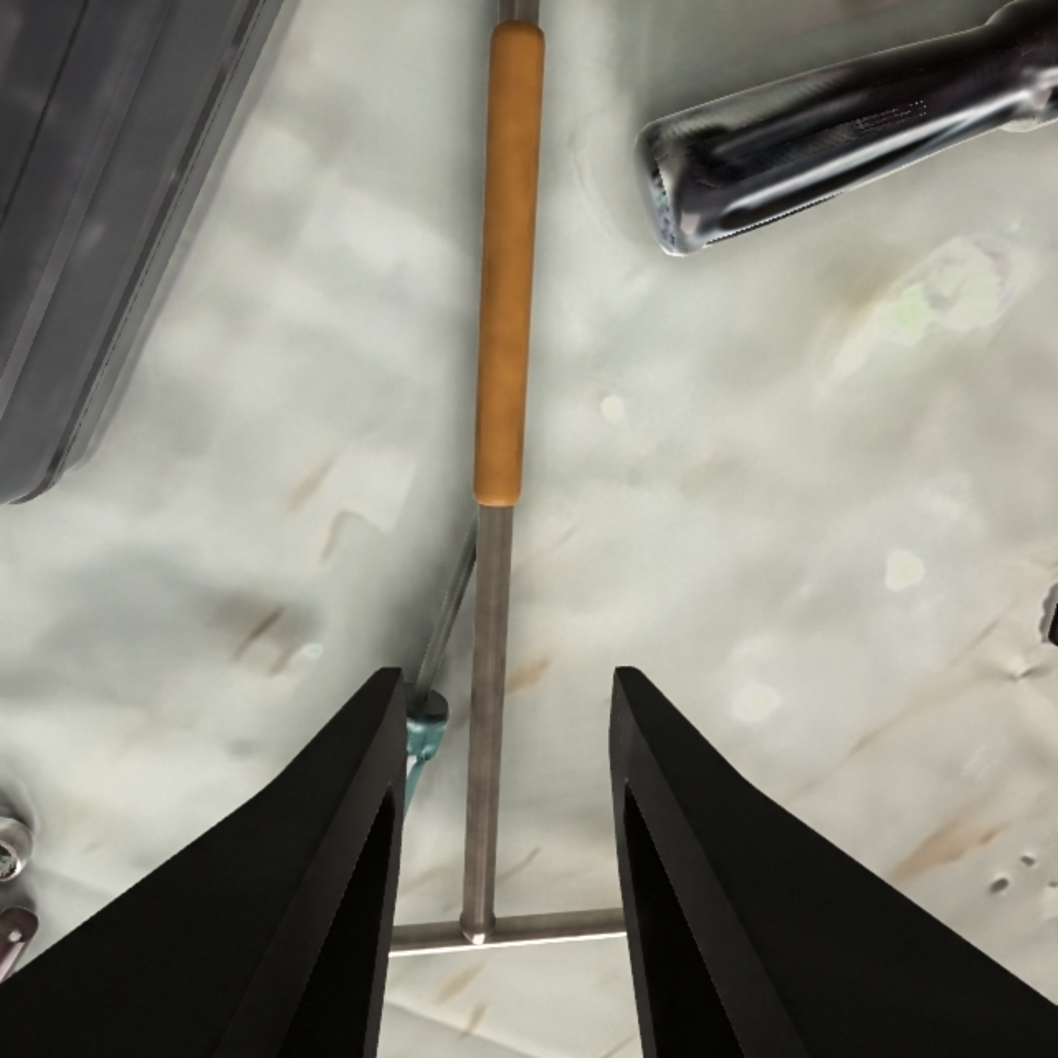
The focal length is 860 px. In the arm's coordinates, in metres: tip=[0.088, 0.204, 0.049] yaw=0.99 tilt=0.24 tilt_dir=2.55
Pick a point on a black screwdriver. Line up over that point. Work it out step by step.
Black screwdriver: at (829, 147)
Spot straight below the gripper: (506, 525)
Offset right in the picture ≈ 0.061 m
Offset up in the picture ≈ 0.076 m
Picture right, in the arm's axes = (cos(yaw), sin(yaw)) = (cos(0.99), sin(0.99)) = (0.549, 0.836)
Picture up, in the arm's axes = (-sin(yaw), cos(yaw)) = (-0.836, 0.549)
Move = offset right * picture right + offset up * picture up = 0.061 * (0.549, 0.836) + 0.076 * (-0.836, 0.549) = (-0.030, 0.093) m
Goal = tip + move = (0.088, 0.204) + (-0.030, 0.093) = (0.058, 0.297) m
Length of the move = sqrt((-0.030)^2 + 0.093^2) = 0.098 m
Lined up before the move (within 0.02 m)? 0.098 >= 0.02, so no
